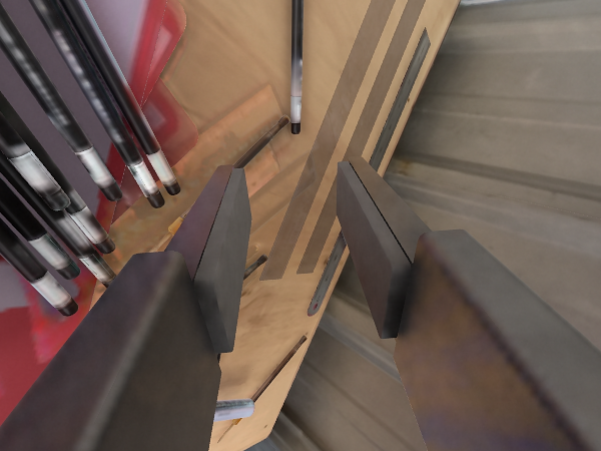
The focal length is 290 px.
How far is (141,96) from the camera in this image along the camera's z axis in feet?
0.438

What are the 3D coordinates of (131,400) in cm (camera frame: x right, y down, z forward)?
(-1.5, 1.5, 2.5)

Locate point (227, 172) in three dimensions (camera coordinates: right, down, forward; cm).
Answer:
(-2.0, -1.4, 7.9)

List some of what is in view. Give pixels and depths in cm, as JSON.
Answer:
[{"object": "translucent strip", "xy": [330, 130], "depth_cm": 24.3}]

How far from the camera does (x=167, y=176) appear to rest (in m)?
0.145

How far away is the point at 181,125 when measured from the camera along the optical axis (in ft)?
0.499

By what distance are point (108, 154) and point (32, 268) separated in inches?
2.17

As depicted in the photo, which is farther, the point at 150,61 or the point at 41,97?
the point at 150,61

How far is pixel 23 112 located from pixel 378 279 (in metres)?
0.137

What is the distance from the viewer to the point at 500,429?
0.026 metres

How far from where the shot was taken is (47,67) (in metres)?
0.108

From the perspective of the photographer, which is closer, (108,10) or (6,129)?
(6,129)

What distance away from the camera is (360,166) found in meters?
0.078

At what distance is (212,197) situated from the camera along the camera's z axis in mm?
66

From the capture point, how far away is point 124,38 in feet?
0.400

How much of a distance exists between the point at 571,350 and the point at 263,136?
18.7 centimetres

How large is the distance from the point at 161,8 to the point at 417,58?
269 mm

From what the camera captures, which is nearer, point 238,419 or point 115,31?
point 115,31
